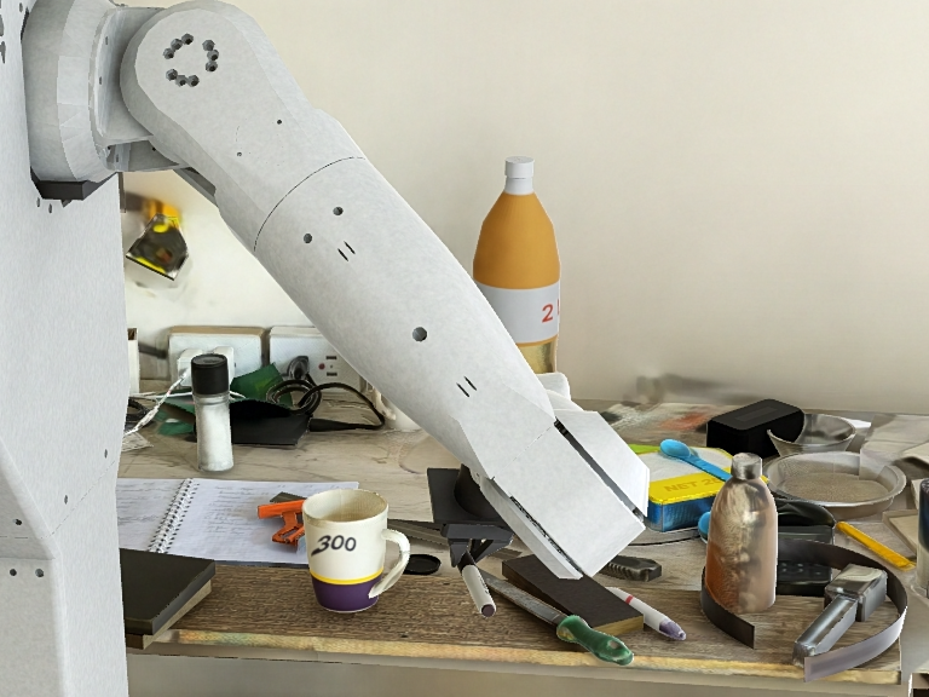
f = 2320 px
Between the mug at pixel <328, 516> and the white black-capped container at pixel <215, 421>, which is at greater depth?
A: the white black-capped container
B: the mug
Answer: A
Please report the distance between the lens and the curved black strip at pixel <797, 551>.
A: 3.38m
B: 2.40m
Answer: B
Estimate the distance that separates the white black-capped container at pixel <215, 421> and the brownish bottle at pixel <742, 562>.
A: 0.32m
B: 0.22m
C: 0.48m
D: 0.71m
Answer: D
